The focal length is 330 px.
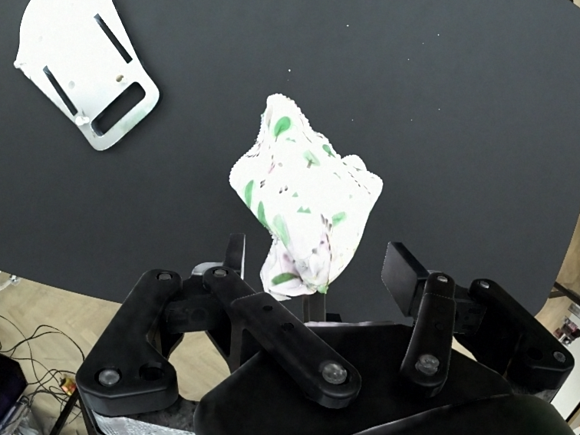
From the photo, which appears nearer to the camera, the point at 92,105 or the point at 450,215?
the point at 92,105

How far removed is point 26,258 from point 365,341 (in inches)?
24.76

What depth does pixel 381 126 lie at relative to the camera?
0.45 m

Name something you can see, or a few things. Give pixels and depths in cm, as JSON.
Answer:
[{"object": "white metal plate", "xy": [92, 53], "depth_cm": 35.3}, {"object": "white patterned cloth", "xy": [285, 160], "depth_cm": 18.9}]

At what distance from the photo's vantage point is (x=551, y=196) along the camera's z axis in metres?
0.52

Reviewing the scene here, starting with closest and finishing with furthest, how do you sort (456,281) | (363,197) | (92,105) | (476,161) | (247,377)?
(247,377)
(363,197)
(92,105)
(476,161)
(456,281)

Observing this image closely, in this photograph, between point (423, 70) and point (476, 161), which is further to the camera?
point (476, 161)

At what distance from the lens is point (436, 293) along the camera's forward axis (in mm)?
109

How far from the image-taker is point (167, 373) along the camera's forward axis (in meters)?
0.07

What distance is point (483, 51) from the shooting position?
41.7 cm

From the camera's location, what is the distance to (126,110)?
0.41m

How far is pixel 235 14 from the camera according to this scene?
14.82 inches

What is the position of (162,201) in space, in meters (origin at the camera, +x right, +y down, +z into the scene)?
(-0.185, -0.022, 0.454)

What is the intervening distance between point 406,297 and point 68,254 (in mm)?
540

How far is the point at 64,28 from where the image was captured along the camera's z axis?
0.33 meters

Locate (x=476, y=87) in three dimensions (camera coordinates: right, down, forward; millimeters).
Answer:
(298, -195, 436)

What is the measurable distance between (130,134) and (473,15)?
55.8 cm

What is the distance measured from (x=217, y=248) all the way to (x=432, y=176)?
0.35 m
